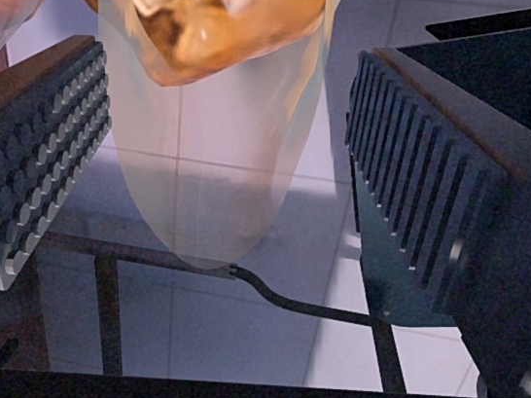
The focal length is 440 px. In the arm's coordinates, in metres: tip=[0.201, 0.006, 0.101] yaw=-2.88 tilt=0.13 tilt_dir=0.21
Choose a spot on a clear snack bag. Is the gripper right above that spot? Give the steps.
Clear snack bag: at (205, 1)
Where the gripper would land: (265, 12)
Error right in the picture ~ -0.027 m
Error up in the picture ~ 0.004 m
Picture right, in the arm's axes = (cos(yaw), sin(yaw)) = (cos(-2.88), sin(-2.88)) = (-0.966, -0.259)
Picture up, in the arm's axes = (-sin(yaw), cos(yaw)) = (0.259, -0.966)
Move = error right * picture right + error up * picture up = -0.027 * (-0.966, -0.259) + 0.004 * (0.259, -0.966) = (0.027, 0.003) m
New position = tip + move = (0.201, 0.006) + (0.027, 0.003) = (0.228, 0.009) m
Distance to move = sqrt(0.027**2 + 0.003**2) = 0.027 m
Lined up (within 0.02 m)? 0.027 >= 0.02, so no
